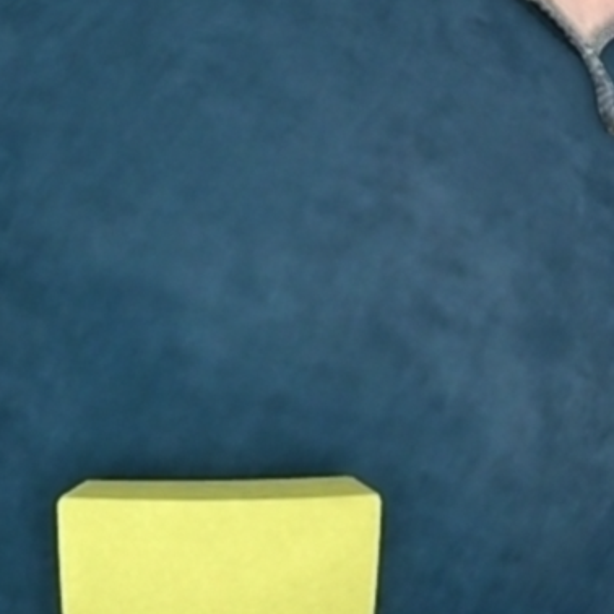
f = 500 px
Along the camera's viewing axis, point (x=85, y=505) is 86mm out.
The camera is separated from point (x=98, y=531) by 86mm.
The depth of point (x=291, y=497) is 95mm.
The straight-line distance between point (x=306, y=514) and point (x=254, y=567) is 15mm.
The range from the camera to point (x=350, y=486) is 106mm.
